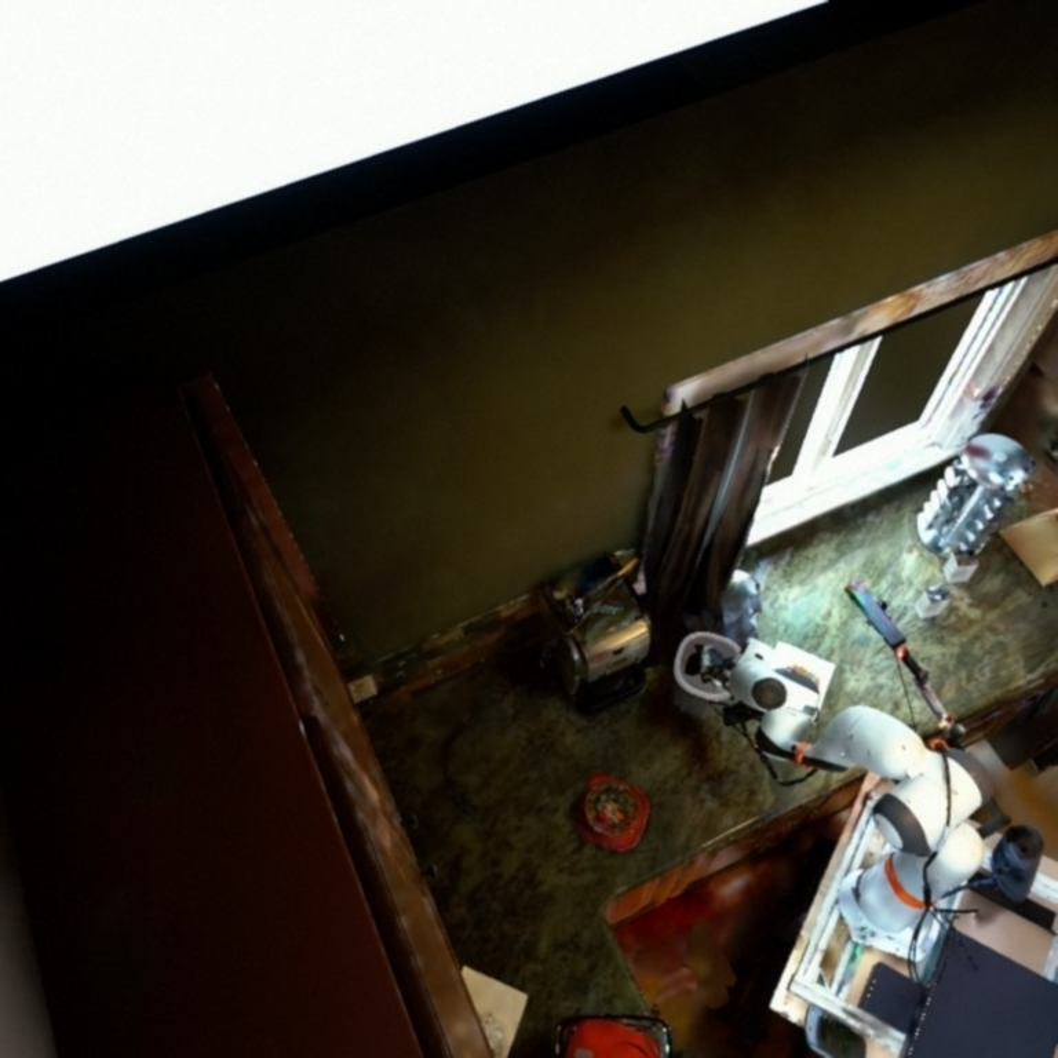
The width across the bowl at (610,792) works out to 12 centimetres.
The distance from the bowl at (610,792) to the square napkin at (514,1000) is 50 centimetres.
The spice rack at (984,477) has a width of 17 centimetres.
